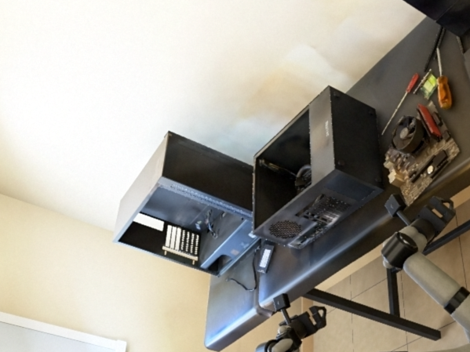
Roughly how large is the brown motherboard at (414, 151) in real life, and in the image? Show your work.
Actual span ≈ 21.5 cm
Endpoints: (389, 179), (443, 121)
Apparent span = √((443 - 389)² + (179 - 121)²) = 79 px
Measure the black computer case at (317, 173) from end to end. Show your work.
Actual span ≈ 53.0 cm
Endpoints: (253, 235), (376, 118)
Apparent span = √((376 - 253)² + (235 - 118)²) = 170 px
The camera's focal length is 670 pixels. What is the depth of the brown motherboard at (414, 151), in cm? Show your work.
Depth = focal length · actual span / apparent span = 670 · 21.5 / 79 = 182.3 cm
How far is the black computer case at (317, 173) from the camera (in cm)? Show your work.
Depth = focal length · actual span / apparent span = 670 · 53.0 / 170 = 208.9 cm
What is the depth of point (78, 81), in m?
2.355
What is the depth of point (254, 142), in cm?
261.8
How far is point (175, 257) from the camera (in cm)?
260.3
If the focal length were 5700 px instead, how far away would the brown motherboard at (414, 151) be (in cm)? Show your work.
Depth = focal length · actual span / apparent span = 5700 · 21.5 / 79 = 1551.3 cm
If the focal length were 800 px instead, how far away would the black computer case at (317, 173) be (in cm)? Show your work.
Depth = focal length · actual span / apparent span = 800 · 53.0 / 170 = 249.4 cm
